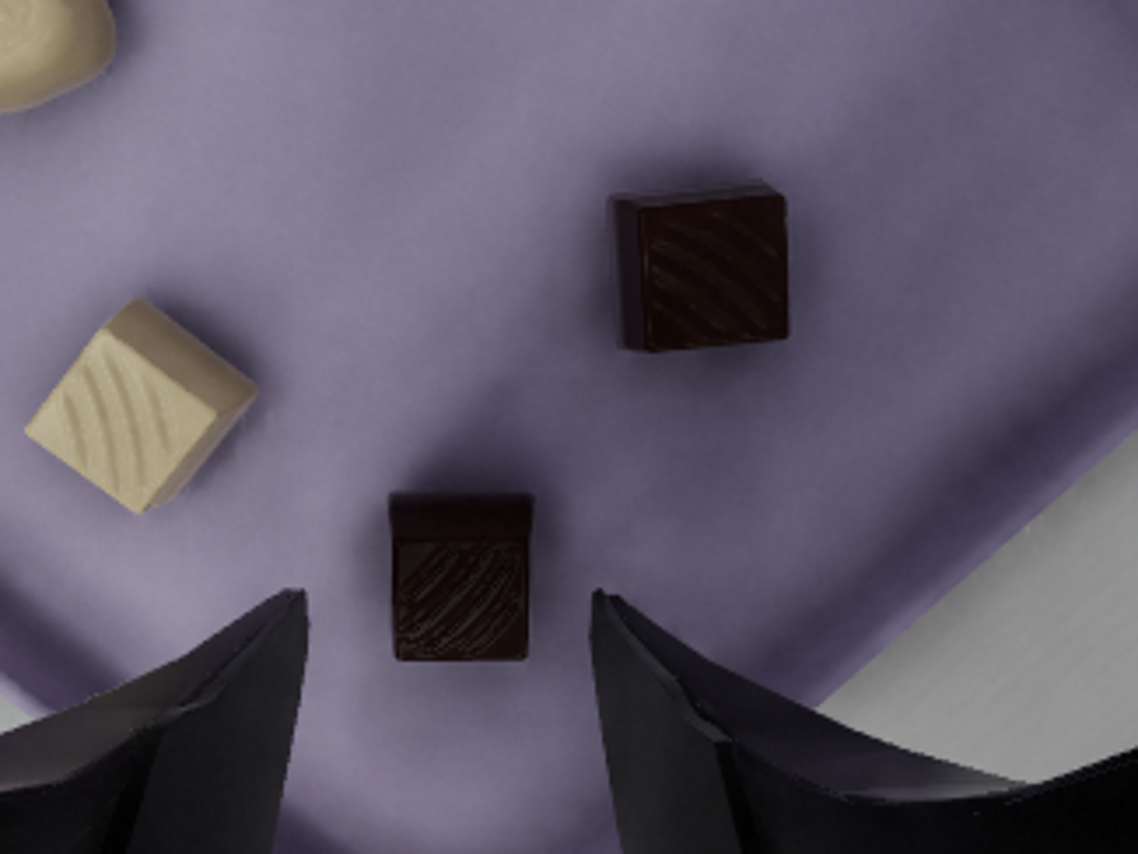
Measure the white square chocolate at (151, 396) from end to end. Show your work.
Physical span ≈ 2.8 cm
Edges: (88, 478), (196, 339)
Apparent span = √((196 − 88)² + (478 − 339)²) = 176 px
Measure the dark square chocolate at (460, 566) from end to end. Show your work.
Physical span ≈ 2.8 cm
Edges: (460, 490), (460, 660)
Apparent span = 660 − 490 = 170 px
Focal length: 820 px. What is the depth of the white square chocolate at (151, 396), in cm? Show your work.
Distance from the camera = focal length × physical span / apparent span = 820 × 2.8 / 176 = 13.0 cm
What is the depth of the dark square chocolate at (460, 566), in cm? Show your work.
Distance from the camera = focal length × physical span / apparent span = 820 × 2.8 / 170 = 13.5 cm
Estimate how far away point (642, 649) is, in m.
0.099
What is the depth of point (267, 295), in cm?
14.1
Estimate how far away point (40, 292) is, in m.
0.141
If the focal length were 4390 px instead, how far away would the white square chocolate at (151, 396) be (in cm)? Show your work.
Distance from the camera = focal length × physical span / apparent span = 4390 × 2.8 / 176 = 69.8 cm
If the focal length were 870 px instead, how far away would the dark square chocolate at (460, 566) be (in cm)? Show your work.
Distance from the camera = focal length × physical span / apparent span = 870 × 2.8 / 170 = 14.3 cm
